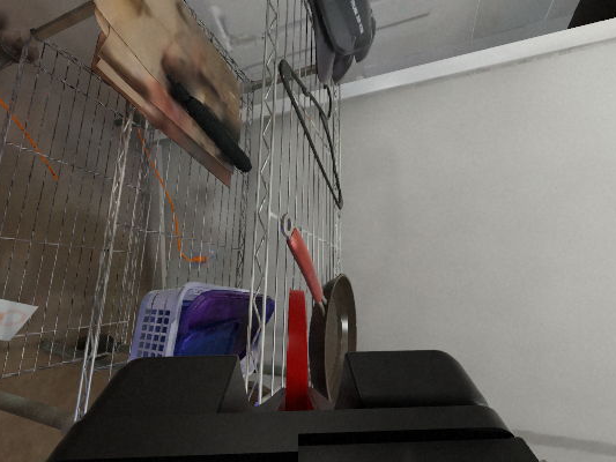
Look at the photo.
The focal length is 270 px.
- Please report the distance between the lens and the black furled folding umbrella seen at (232, 151). I need it in millimetres. Reply in plain English.
- The distance from the camera to the black furled folding umbrella seen at (232, 151) is 725mm.
- Please report the distance between the lens and the frying pan seen at (335, 311). I need it in millimetres. Reply in plain English.
- The distance from the camera to the frying pan seen at (335, 311) is 634mm.
- Please report the distance between the lens and the plastic basket seen at (171, 303). I need it in millimetres. Reply in plain English.
- The distance from the camera to the plastic basket seen at (171, 303) is 474mm.
- Please report the distance between the lens and the round red lid seen at (295, 356). I need it in millimetres. Reply in plain English.
- The distance from the camera to the round red lid seen at (295, 356) is 142mm.
- Please report the distance between the lens and the flat tan slab seen at (210, 62). I need it in millimetres. Reply in plain English.
- The distance from the camera to the flat tan slab seen at (210, 62) is 721mm.
- Please report the distance between the lens and pixel (511, 262). I need it in millimetres. Reply in plain English.
- The distance from the camera to pixel (511, 262) is 823mm.
- How far apart, point to point, are the black furled folding umbrella seen at (232, 151) and the flat tan slab seen at (210, 62)? I need it in millimetres. Reply in plain English.
- The 3D distance between the black furled folding umbrella seen at (232, 151) and the flat tan slab seen at (210, 62) comes to 241mm.
- Which one's nearer, pixel (176, 29) or pixel (12, 459)? Reply in plain English.
- Of pixel (176, 29) and pixel (12, 459), the shallower in depth is pixel (176, 29).
